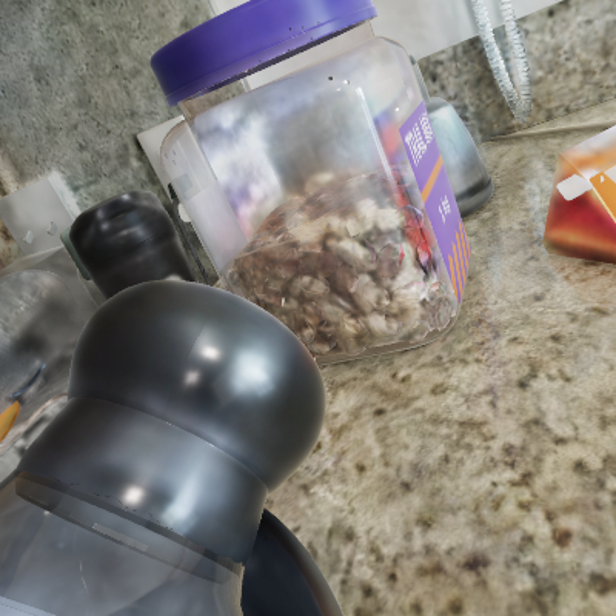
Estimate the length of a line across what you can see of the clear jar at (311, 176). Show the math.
True size ≈ 14.5 cm
Opposite edges: (266, 61), (380, 353)
Size in the image = sqrt((380 - 266)^2 + (353 - 61)^2) = 313 px
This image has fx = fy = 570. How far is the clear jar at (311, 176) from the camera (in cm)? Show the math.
Distance from the camera = focal length * true size / size in the image = 570 * 14.5 / 313 = 26.4 cm
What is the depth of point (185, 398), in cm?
9.6
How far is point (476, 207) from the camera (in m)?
0.439
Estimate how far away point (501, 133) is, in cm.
61.6
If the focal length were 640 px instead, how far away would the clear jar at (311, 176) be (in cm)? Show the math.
Distance from the camera = focal length * true size / size in the image = 640 * 14.5 / 313 = 29.6 cm
